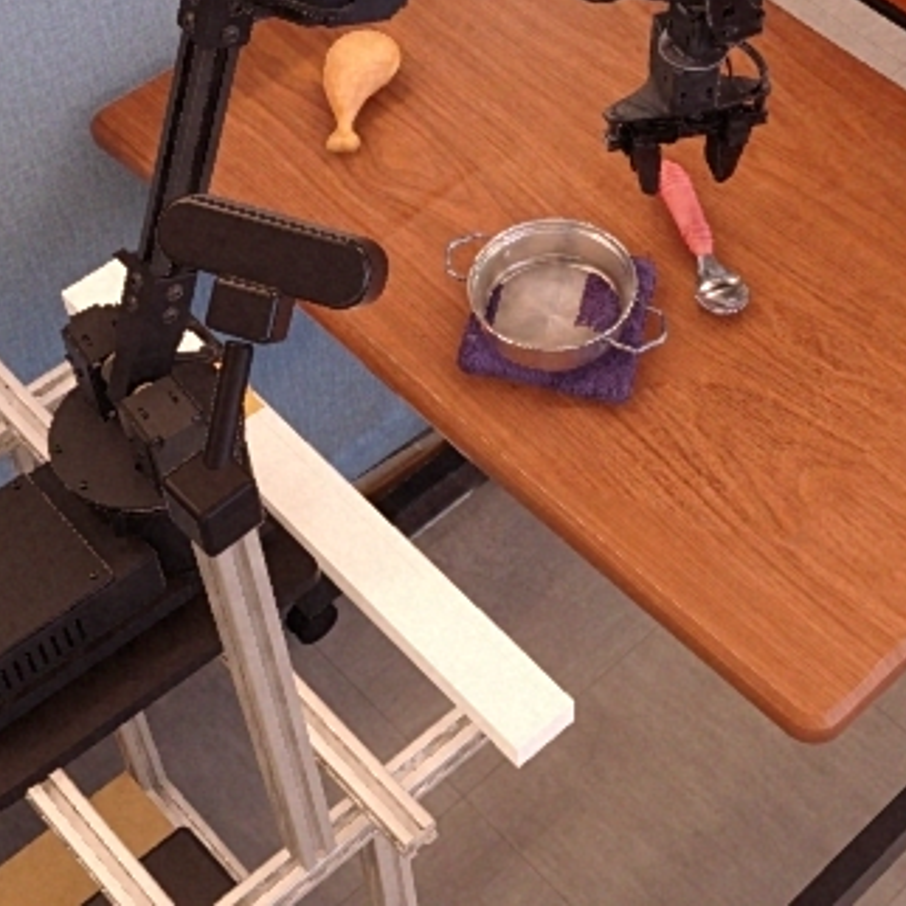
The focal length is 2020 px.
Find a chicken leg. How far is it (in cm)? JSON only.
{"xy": [353, 77], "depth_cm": 130.0}
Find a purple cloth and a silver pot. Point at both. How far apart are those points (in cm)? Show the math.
Purple cloth: pixel (474, 355), depth ~ 116.8 cm
Silver pot: pixel (533, 322), depth ~ 118.4 cm
Gap across the image ~ 3.8 cm
Depth gap = 118.4 - 116.8 = 1.6 cm
Straight-line distance = sqrt(gap across the image**2 + depth gap**2) = sqrt(3.8**2 + 1.6**2) = 4.1 cm
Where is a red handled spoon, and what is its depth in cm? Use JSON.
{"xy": [690, 218], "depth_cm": 123.7}
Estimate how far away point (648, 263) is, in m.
1.215
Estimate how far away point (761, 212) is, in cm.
126.5
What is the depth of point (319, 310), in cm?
121.6
